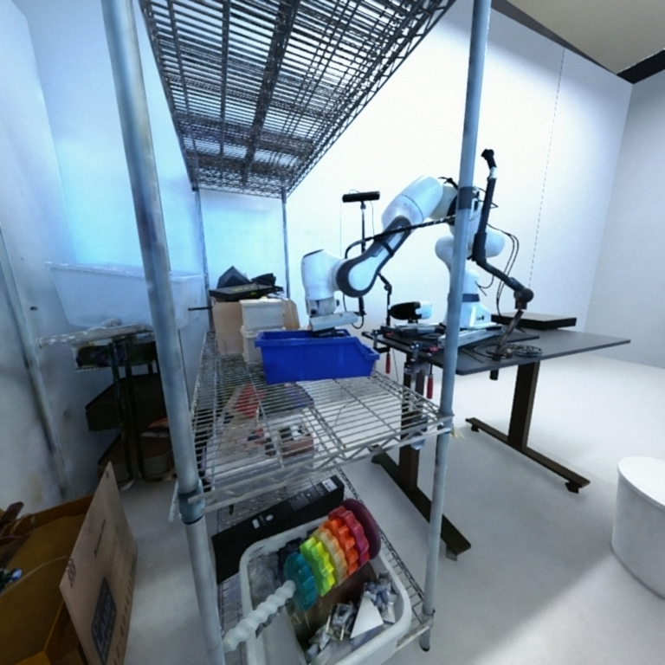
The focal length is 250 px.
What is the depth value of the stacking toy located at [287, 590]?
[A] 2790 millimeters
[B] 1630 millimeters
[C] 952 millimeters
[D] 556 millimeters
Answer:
D
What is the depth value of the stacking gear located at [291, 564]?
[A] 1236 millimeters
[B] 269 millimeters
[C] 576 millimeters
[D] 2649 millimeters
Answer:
C
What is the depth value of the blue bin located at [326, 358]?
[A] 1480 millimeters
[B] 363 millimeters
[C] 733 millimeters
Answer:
C
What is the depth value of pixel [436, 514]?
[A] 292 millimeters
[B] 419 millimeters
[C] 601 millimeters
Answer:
C
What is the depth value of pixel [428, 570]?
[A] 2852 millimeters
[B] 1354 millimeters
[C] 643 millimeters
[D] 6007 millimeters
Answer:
C
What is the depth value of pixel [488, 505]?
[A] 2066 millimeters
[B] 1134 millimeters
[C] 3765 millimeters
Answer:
B
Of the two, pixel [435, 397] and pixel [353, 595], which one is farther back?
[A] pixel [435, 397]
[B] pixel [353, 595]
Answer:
A
